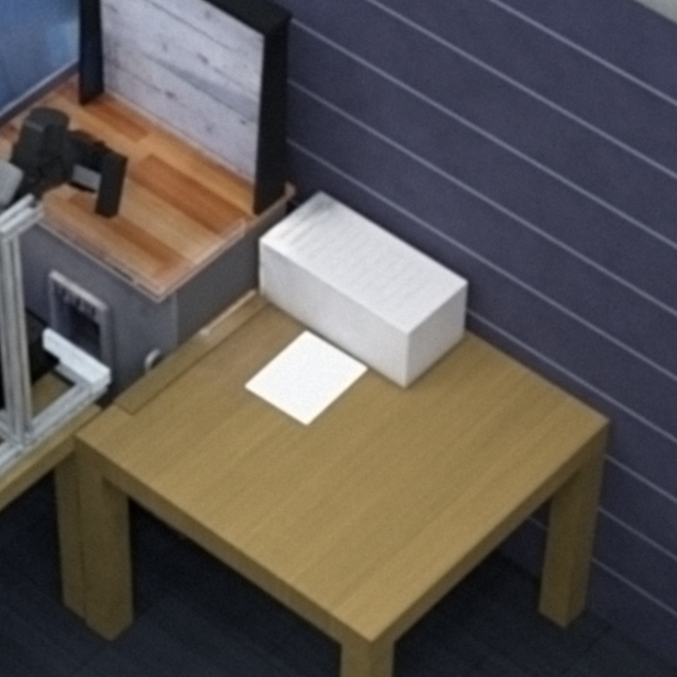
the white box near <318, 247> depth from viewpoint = 4.37 meters
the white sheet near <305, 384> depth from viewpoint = 4.35 meters
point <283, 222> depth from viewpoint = 4.41 meters
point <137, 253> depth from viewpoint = 4.32 meters
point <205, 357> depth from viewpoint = 4.38 meters
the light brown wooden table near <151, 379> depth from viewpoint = 4.34 meters
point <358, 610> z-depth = 4.07 meters
